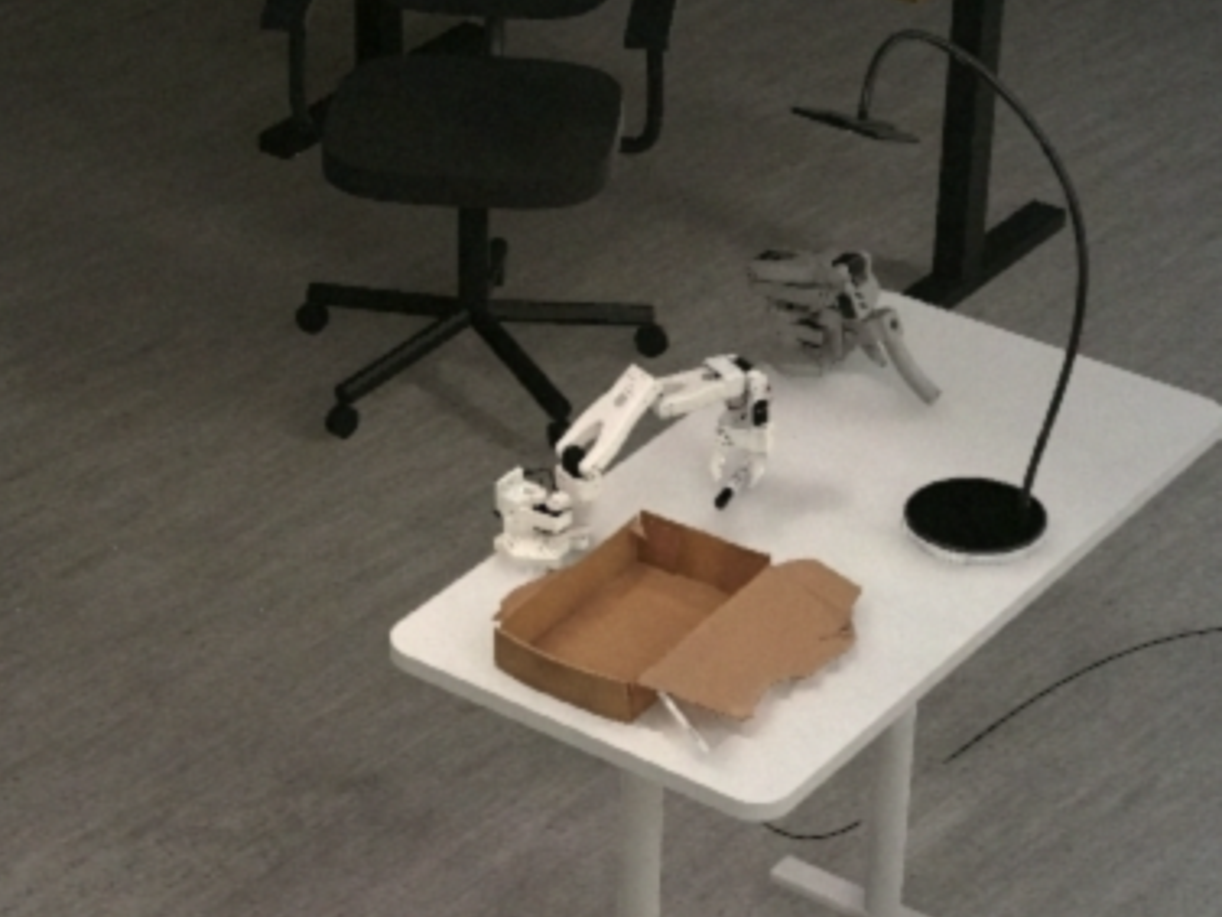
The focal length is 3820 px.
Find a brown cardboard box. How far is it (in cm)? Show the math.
Pixel: (775, 622)
Endpoints: (518, 585), (815, 671)
Span in pixels = √((815 - 518)² + (671 - 585)²) = 309 px
True span ≈ 35.9 cm
Depth = focal length · true span / span in pixels = 3820 · 35.9 / 309 = 443.8 cm
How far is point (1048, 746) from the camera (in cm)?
556.6
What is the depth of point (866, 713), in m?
4.34
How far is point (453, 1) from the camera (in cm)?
637.9
